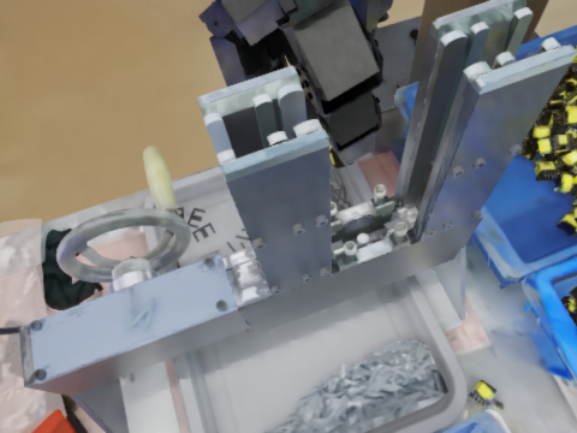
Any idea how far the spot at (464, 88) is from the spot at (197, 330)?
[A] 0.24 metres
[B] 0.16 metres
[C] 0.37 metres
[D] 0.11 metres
[A]
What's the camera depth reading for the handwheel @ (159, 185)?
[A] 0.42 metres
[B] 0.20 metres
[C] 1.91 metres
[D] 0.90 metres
[A]
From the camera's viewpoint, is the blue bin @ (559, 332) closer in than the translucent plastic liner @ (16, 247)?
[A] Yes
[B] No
[A]
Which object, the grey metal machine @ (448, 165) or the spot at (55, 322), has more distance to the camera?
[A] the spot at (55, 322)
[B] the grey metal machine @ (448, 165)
[A]
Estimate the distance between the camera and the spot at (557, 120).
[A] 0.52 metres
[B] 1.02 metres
[A]
